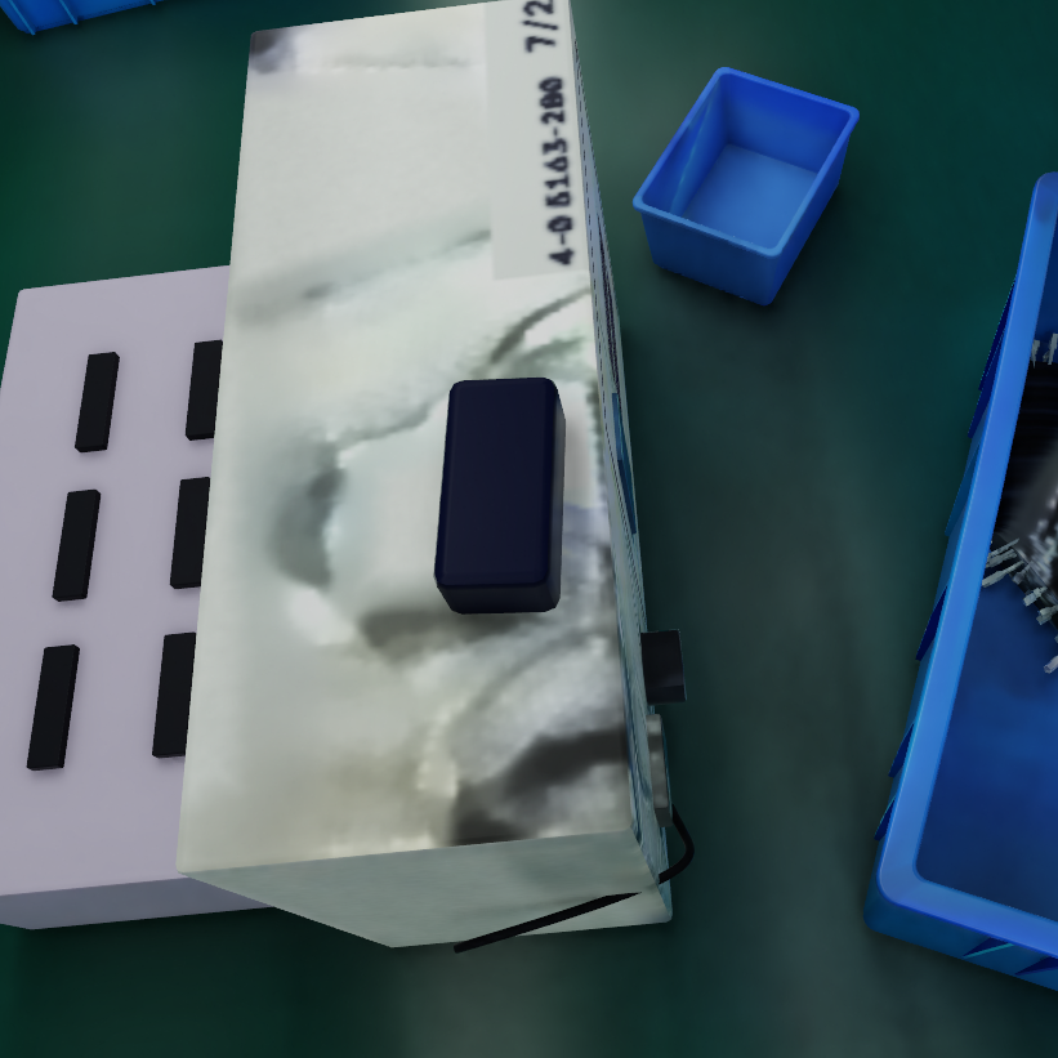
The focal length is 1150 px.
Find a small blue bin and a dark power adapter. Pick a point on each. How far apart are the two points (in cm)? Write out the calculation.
Small blue bin: pixel (701, 195), depth: about 92.2 cm
Dark power adapter: pixel (517, 565), depth: about 43.9 cm
Offset across the image: about 29.4 cm
Depth offset = 92.2 - 43.9 = 48.3 cm
Straight-line distance = sqrt(offset across the image^2 + depth offset^2) = sqrt(29.4^2 + 48.3^2) = 56.5 cm
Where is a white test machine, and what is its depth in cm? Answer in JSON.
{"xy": [222, 423], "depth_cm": 51.3}
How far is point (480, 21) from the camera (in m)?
0.608
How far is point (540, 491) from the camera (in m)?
0.451
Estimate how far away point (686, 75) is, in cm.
99.1
